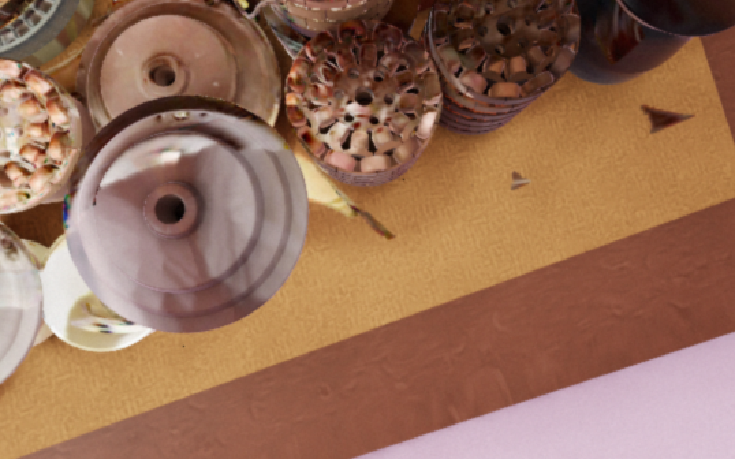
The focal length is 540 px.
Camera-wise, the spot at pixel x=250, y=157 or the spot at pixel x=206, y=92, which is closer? The closer one is the spot at pixel x=250, y=157.
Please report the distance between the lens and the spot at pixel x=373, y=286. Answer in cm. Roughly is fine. About 52 cm from the camera.
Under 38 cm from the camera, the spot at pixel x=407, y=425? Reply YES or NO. NO
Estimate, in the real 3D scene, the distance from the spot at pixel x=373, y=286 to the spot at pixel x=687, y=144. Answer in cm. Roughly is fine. Around 34 cm.
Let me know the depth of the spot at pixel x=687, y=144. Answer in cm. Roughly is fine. Roughly 52 cm from the viewpoint.
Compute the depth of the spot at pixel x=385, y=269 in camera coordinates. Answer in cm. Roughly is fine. The camera is 52 cm from the spot at pixel x=385, y=269.
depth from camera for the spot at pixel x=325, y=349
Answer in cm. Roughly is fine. Maybe 52 cm.
